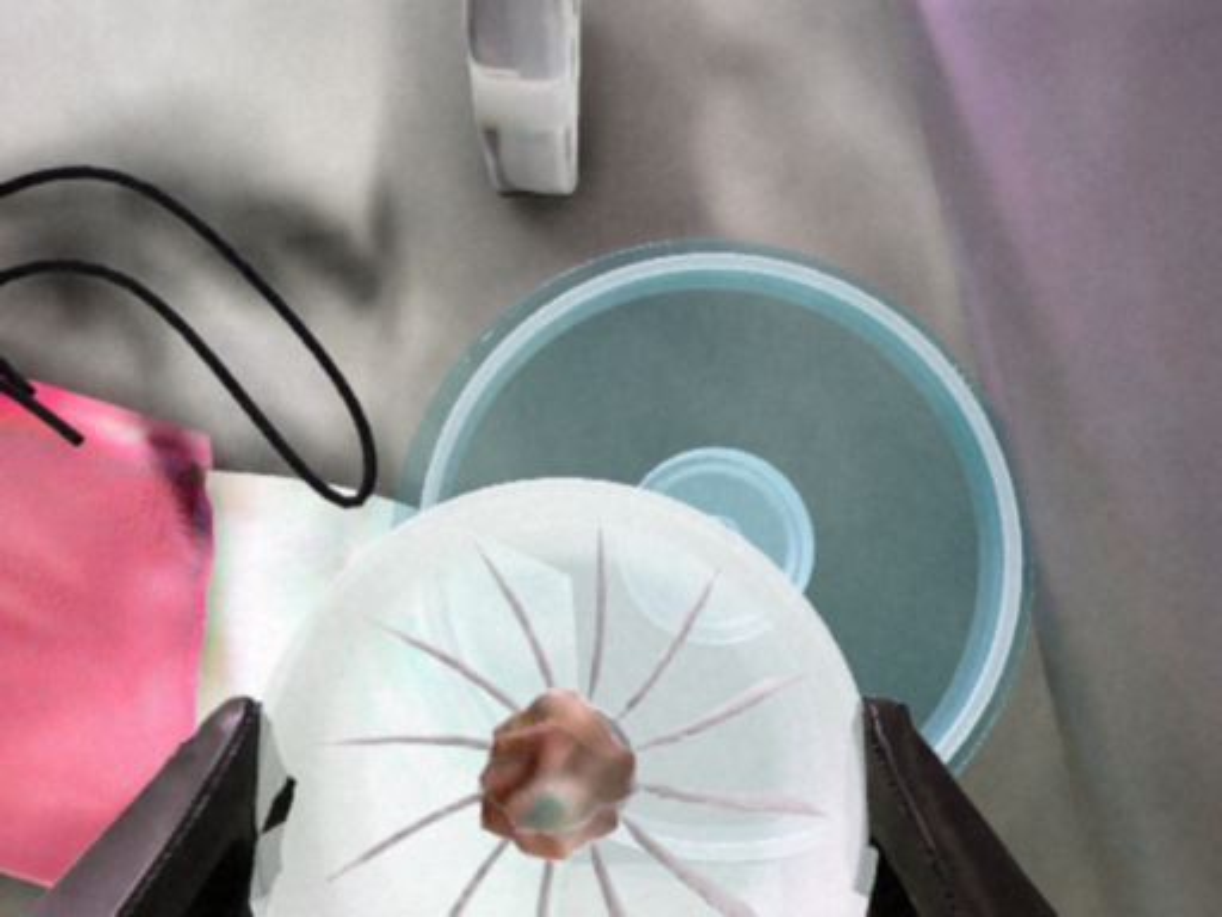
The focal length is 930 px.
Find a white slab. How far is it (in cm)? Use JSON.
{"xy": [519, 51], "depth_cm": 13.3}
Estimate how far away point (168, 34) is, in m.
0.190
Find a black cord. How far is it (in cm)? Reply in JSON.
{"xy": [113, 278], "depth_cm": 17.6}
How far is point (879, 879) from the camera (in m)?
0.099
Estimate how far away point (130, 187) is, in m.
0.177
